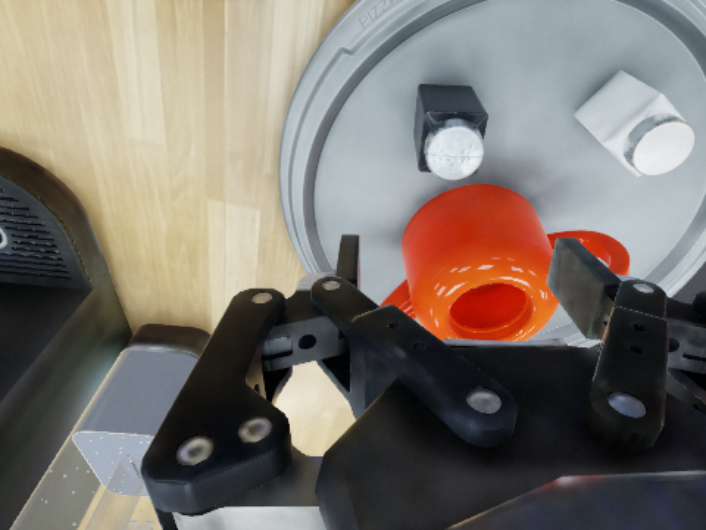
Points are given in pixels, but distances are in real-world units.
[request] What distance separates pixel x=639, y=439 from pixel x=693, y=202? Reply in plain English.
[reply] About 31.7 centimetres.
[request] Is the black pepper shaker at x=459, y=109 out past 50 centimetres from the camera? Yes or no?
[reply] No
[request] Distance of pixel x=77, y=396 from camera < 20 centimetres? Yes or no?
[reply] No
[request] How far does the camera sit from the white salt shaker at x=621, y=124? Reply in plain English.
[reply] I'd say 21.8 centimetres.
